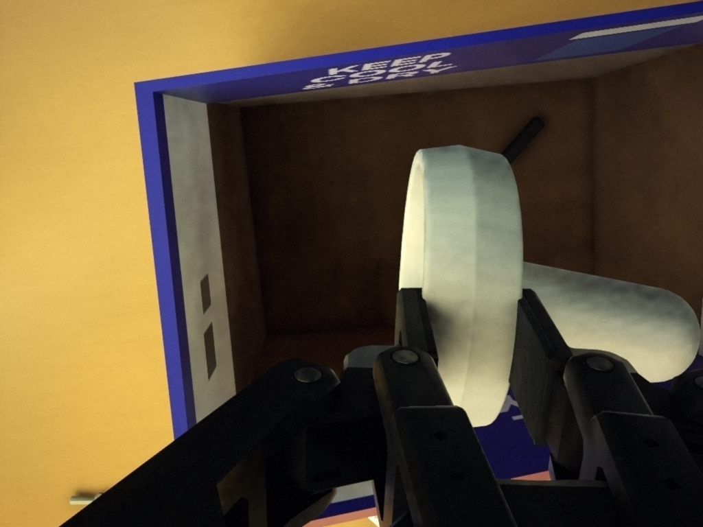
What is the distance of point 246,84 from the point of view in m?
0.222

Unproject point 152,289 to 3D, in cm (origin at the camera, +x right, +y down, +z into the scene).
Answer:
(-13.5, 1.7, 45.1)

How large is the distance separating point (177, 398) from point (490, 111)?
29.2 cm

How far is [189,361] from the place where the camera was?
0.761ft

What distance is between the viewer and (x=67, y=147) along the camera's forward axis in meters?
0.431

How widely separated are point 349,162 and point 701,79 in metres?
0.207

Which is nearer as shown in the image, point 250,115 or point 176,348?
point 176,348

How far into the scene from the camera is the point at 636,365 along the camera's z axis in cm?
21.2

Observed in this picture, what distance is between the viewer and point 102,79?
423 mm

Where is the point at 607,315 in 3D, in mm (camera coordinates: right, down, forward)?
(81, 16, 209)

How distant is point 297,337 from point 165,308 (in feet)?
0.773

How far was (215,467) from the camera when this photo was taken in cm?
9.6

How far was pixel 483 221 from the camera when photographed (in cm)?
16.2

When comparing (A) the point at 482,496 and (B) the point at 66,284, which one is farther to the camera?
(B) the point at 66,284

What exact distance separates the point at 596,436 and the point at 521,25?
1.218ft

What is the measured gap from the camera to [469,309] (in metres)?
0.158

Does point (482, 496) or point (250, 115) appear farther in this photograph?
point (250, 115)
